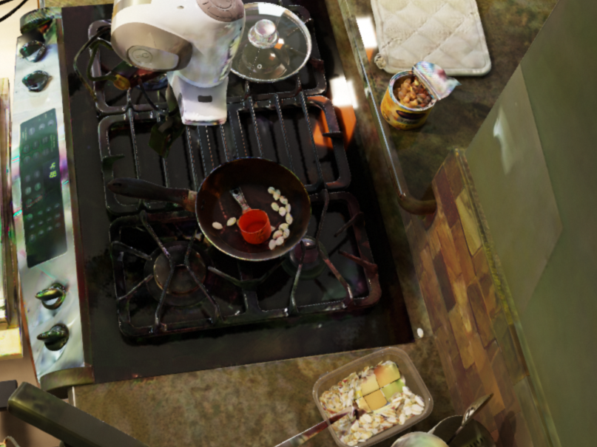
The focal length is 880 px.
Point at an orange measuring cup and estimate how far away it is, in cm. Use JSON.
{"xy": [259, 224], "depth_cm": 154.3}
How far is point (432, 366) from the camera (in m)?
1.52
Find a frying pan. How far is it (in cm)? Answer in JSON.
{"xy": [262, 173], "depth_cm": 158.7}
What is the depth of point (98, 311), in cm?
152.1
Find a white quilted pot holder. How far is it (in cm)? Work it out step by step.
Position in the image: (410, 21)
Edge pixels: (376, 32), (483, 32)
Size in pixels = 483 − 376 = 107 px
Physical size ≈ 20.2 cm
Depth = focal length × physical size ÷ size in pixels = 880 × 20.2 ÷ 107 = 166.1 cm
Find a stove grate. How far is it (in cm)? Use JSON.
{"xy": [350, 303], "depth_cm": 151.0}
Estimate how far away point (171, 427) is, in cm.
143.7
